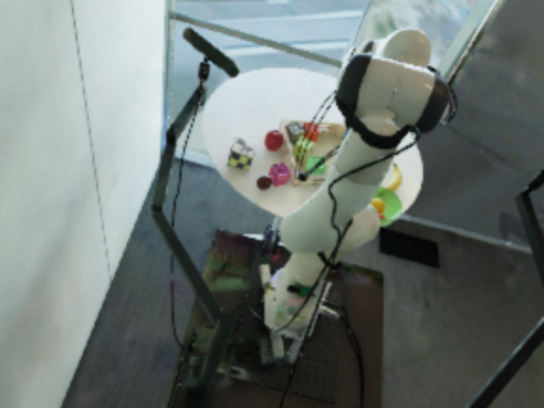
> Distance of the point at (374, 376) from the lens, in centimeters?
124.0 centimetres.
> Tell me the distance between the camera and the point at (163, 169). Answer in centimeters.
96.6 centimetres.
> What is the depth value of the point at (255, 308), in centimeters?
128.2 centimetres.
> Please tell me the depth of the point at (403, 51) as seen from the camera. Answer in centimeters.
92.5 centimetres.
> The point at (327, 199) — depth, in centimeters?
96.8 centimetres.
